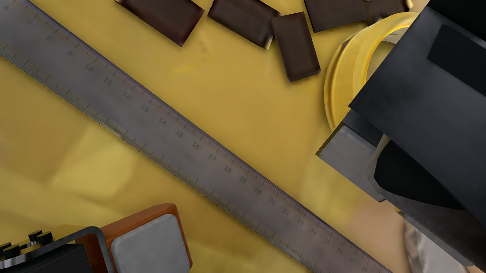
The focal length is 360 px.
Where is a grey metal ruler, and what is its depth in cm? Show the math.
Position in the image: (219, 184)
Edge pixels: (169, 172), (201, 129)
Size in pixels = √((201 - 169)² + (172 - 129)²) = 54 px
Real size ≈ 2.6 cm
Depth = focal length × real size / size in pixels = 360 × 2.6 / 54 = 17.3 cm
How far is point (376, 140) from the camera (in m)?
0.109
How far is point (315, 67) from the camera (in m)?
0.202
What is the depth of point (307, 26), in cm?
20.2
